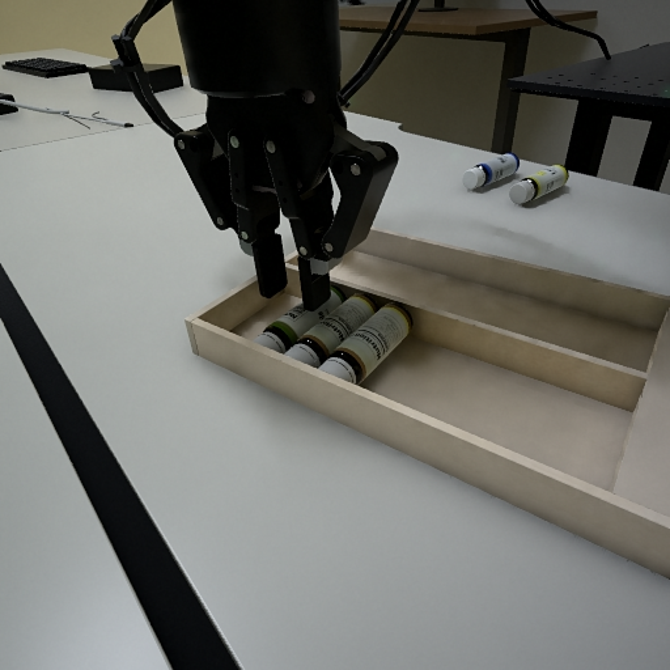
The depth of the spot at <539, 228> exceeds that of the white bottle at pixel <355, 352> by 0.19 meters.
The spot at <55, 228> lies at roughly 0.51 meters from the camera.
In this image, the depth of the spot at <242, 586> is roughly 0.20 meters.
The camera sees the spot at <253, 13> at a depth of 0.20 meters.
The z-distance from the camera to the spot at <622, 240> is 0.44 meters.
